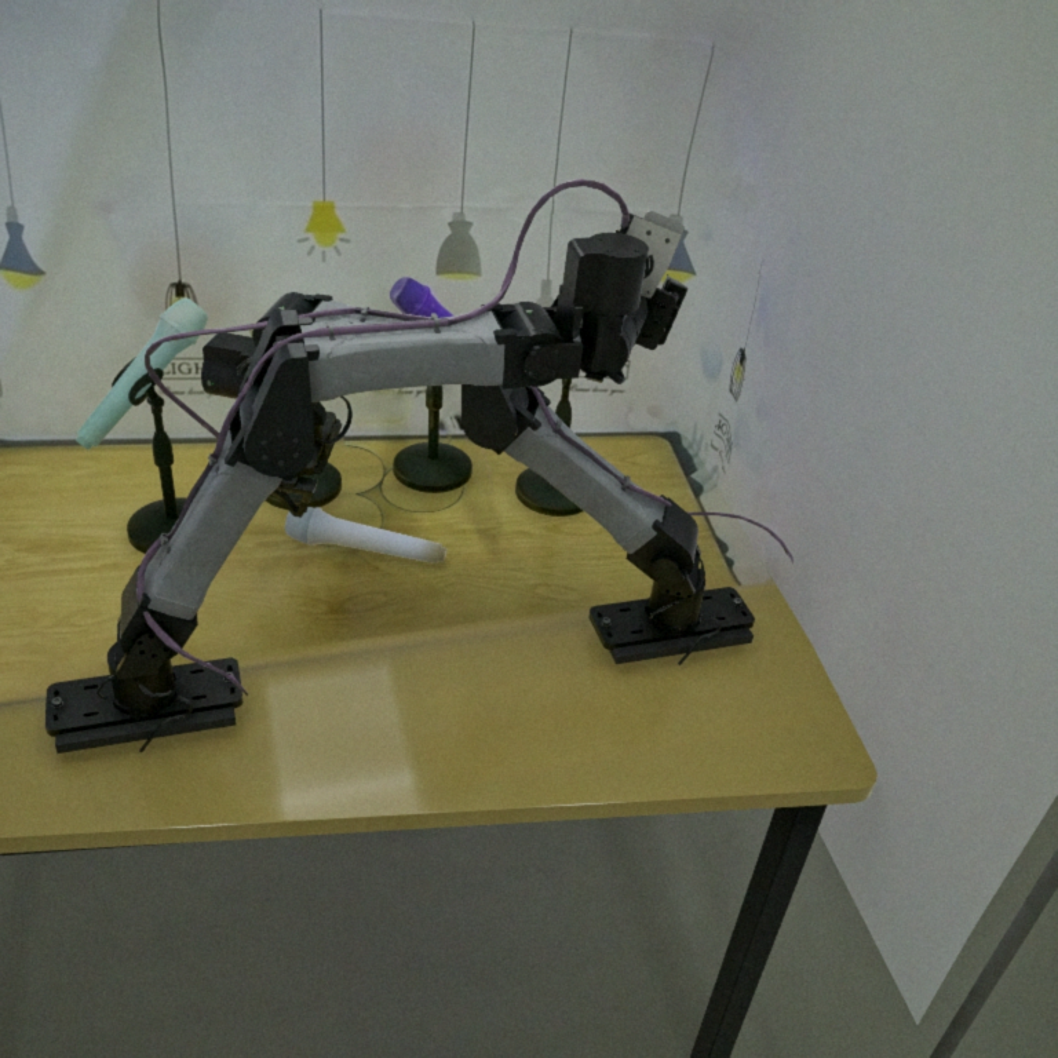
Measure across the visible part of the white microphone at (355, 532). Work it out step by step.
Actual size: about 20.6 cm
Endpoints: (285, 522), (442, 545)
Apparent size = sqrt((442 - 285)^2 + (545 - 522)^2) = 159 px
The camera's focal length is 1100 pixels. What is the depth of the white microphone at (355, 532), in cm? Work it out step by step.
Distance from the camera = focal length * actual size / apparent size = 1100 * 20.6 / 159 = 142.5 cm
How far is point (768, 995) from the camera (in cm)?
181.5
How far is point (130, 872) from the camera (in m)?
1.899
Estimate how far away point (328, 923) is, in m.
1.853
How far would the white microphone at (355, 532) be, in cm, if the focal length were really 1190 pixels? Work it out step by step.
Distance from the camera = focal length * actual size / apparent size = 1190 * 20.6 / 159 = 154.2 cm
